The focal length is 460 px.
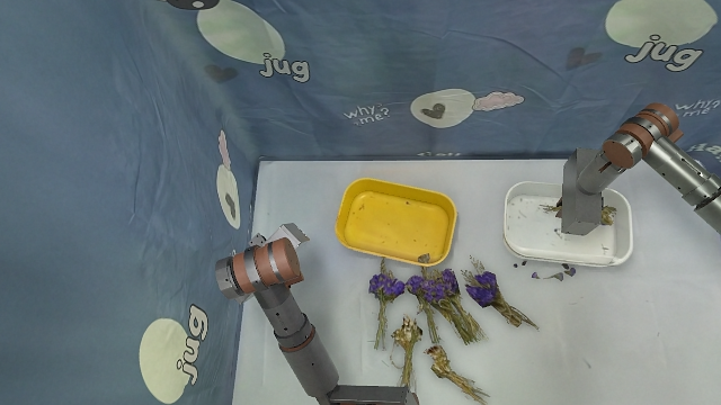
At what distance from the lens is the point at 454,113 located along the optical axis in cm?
89.9

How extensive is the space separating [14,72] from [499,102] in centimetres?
73.6

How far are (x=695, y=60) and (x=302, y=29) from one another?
1.960 feet

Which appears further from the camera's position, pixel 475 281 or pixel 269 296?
pixel 475 281

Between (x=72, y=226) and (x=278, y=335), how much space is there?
299 mm

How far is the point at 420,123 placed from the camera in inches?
36.86

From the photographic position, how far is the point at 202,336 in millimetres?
688

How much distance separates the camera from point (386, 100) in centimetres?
86.0

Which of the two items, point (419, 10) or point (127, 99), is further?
point (419, 10)

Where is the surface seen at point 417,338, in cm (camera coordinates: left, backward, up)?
(-11.3, -92.4, -27.0)

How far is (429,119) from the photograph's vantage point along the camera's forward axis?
36.32 inches

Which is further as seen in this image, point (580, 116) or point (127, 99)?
point (580, 116)

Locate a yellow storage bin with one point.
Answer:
(362, 227)

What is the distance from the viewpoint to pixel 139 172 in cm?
55.7

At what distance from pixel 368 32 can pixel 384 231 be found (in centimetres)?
46.6

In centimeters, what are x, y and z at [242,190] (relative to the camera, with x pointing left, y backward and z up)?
(25.0, -98.7, 2.5)

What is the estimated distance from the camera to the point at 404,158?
3.626 feet

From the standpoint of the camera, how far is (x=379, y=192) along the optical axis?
1.047 metres
